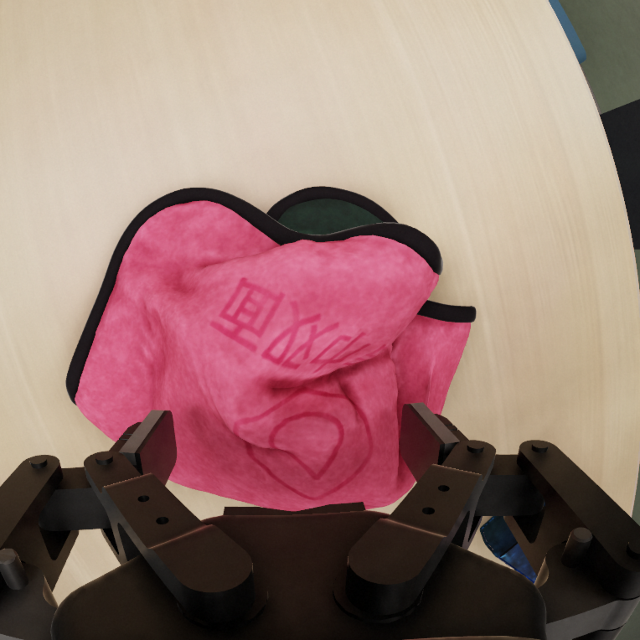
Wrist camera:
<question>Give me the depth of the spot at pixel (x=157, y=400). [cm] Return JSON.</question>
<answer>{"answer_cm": 17.3}</answer>
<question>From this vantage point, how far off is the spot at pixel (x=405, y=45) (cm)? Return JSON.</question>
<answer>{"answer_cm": 19.4}</answer>
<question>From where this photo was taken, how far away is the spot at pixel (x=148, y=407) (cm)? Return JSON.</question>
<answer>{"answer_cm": 17.8}</answer>
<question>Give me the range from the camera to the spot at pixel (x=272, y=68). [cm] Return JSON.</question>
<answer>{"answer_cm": 18.8}</answer>
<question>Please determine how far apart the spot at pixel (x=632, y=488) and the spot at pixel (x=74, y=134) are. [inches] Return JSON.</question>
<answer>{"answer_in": 20.5}</answer>
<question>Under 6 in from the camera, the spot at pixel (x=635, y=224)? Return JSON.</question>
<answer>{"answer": false}</answer>
